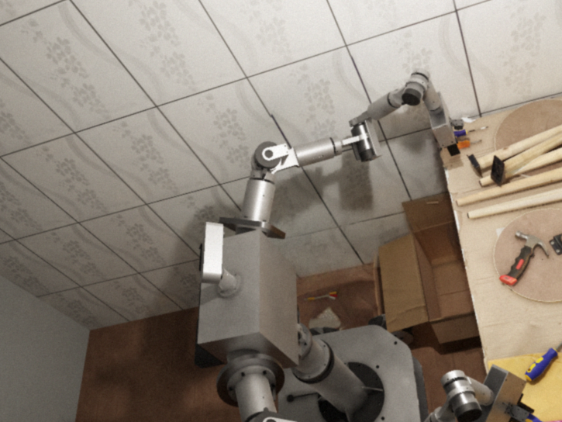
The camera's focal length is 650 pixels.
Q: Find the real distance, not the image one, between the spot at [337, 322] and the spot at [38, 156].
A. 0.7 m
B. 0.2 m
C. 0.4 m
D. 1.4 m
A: D.
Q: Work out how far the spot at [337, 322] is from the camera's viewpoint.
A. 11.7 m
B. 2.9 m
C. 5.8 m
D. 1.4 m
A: B.
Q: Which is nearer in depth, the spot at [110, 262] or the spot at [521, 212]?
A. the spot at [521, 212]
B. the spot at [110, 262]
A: A.
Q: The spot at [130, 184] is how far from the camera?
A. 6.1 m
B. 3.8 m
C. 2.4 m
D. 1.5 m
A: C.
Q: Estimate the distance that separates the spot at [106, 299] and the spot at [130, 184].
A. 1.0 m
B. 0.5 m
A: A.
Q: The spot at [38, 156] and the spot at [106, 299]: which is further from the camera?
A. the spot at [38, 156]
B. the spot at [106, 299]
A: B.
